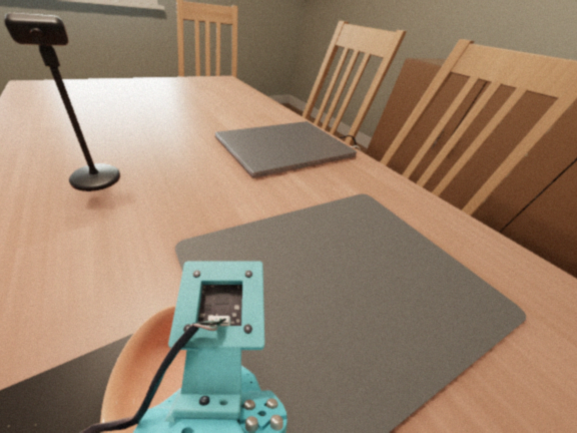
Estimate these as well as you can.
From the look of it, the laptop at <308, 141> is 0.659 meters from the camera.
Seen from the camera, point <406, 299> lies at a depth of 0.353 meters.
The camera is separated from point <278, 225> by 0.412 meters.
In this image, the depth of point <563, 245> is roughly 1.411 meters.
From where the picture was taken, point <308, 317> is about 0.299 meters away.
